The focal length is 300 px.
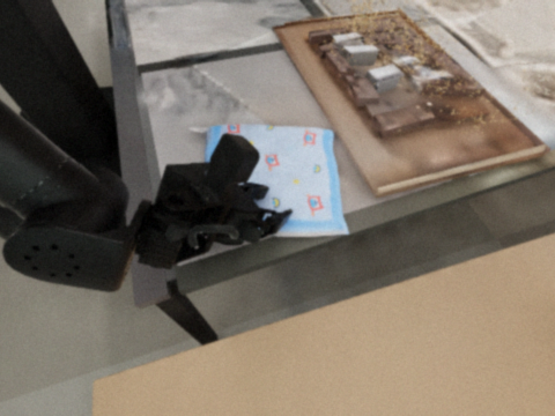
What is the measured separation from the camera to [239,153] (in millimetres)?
354

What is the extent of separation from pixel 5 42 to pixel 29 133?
56.7 cm

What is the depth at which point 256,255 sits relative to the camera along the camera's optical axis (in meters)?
0.508

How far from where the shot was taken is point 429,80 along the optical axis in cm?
70.2

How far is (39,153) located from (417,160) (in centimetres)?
60.7

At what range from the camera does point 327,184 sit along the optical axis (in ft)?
1.914

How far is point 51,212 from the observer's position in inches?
11.57

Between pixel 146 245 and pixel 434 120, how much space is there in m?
0.628

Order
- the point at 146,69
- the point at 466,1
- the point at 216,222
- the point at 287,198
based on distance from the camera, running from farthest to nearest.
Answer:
the point at 466,1
the point at 146,69
the point at 287,198
the point at 216,222

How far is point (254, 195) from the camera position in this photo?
0.546 metres

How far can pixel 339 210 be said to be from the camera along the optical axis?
21.65 inches

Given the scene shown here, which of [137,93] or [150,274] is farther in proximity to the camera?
[137,93]

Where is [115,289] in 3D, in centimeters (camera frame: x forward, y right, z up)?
(33.4, -17.4, -8.7)

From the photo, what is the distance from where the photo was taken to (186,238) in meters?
0.448

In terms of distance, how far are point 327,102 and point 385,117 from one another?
14.5 cm

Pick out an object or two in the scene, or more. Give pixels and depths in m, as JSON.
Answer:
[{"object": "brown architectural model", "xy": [357, 84], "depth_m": 0.698}]

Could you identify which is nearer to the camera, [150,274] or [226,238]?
[226,238]

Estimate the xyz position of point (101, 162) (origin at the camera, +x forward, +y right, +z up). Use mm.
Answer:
(938, -528, 138)
